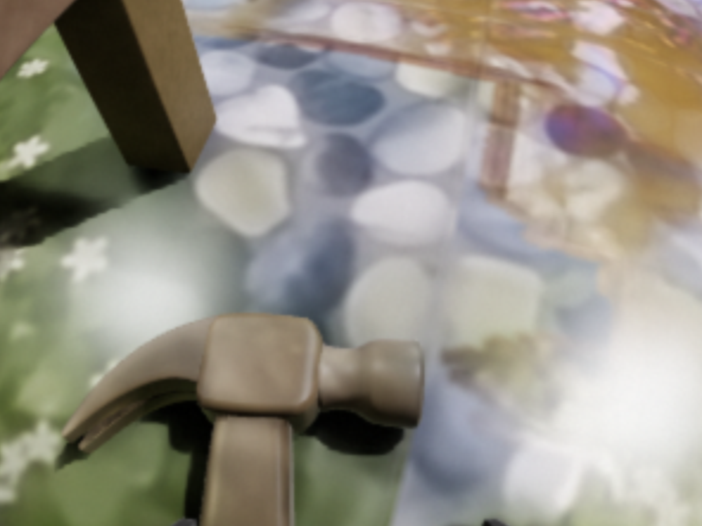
The estimated depth of pixel (167, 36) from the camera is 20.5 centimeters.
In terms of distance to the camera, between pixel (266, 434) and pixel (169, 62) the larger belongs to pixel (169, 62).
Relative to the camera, pixel (81, 411) sits at a depth of 17.3 centimeters.
